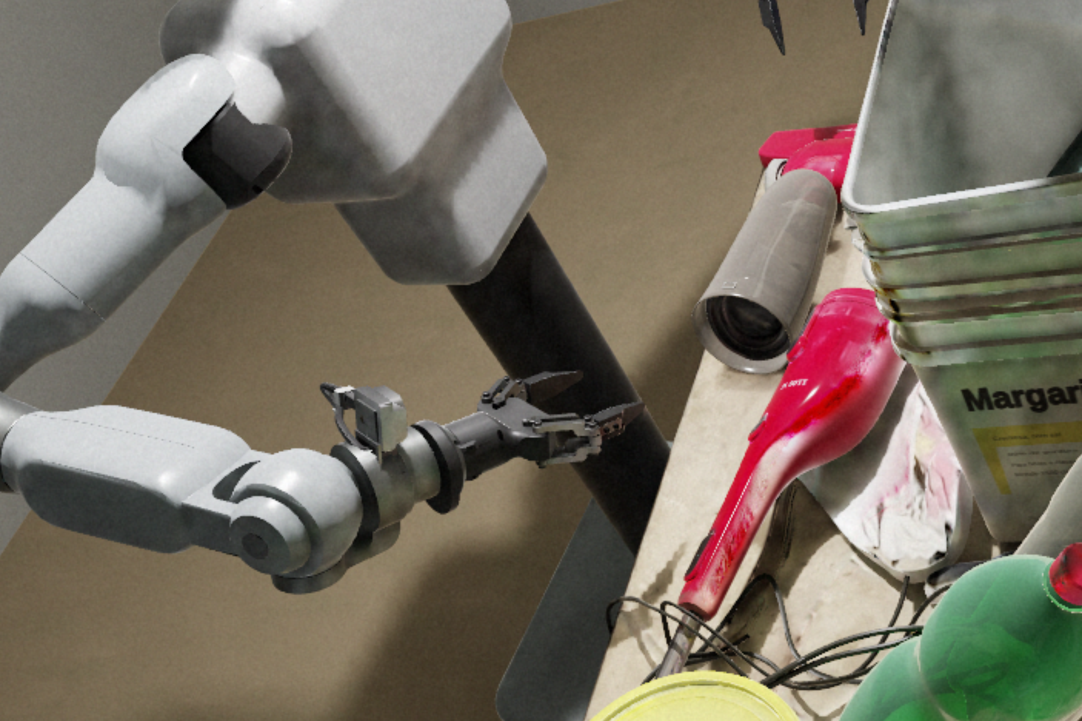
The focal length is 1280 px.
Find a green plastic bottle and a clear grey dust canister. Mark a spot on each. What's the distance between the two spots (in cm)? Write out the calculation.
Green plastic bottle: pixel (942, 684), depth: about 72.9 cm
Clear grey dust canister: pixel (798, 244), depth: about 127.4 cm
Gap across the image: about 34.5 cm
Depth gap = 127.4 - 72.9 = 54.5 cm
Distance = sqrt(gap across the image^2 + depth gap^2) = sqrt(34.5^2 + 54.5^2) = 64.5 cm
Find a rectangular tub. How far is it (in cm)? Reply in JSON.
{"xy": [931, 145], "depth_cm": 100.8}
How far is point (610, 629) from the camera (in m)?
1.182
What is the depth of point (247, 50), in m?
1.138
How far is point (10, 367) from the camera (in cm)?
110.0
